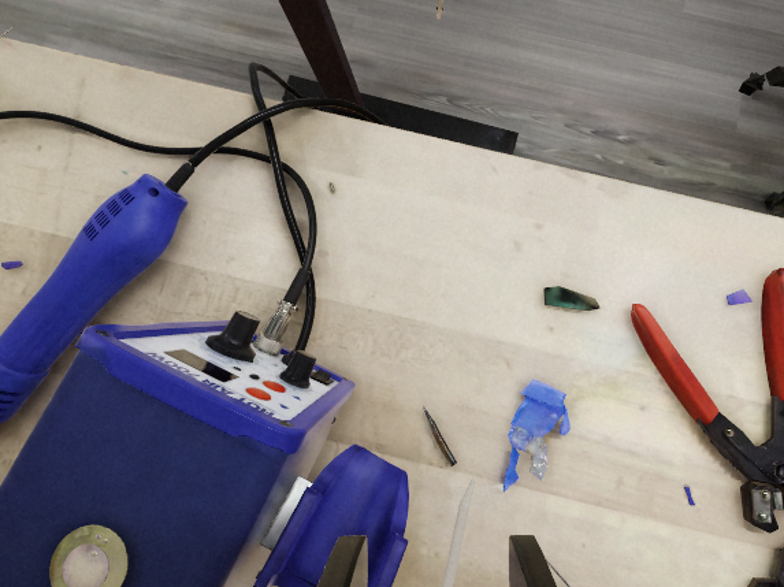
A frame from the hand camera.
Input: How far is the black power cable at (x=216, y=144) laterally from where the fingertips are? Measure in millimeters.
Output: 148 millimeters to the left
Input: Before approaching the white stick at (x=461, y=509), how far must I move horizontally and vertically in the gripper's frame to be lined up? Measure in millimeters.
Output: 17 millimeters to the right, 57 millimeters down
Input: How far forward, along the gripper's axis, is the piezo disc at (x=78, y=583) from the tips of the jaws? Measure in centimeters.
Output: 3.9 centimeters
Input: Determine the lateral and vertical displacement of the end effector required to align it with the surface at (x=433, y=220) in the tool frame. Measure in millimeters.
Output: 2 millimeters to the left, 139 millimeters up
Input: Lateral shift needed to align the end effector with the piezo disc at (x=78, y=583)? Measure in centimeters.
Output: 12.7 centimeters to the left
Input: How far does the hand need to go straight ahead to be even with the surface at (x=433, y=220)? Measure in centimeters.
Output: 18.2 centimeters
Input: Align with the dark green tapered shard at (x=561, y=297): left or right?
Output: right
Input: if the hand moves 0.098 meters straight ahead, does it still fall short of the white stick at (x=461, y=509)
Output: yes
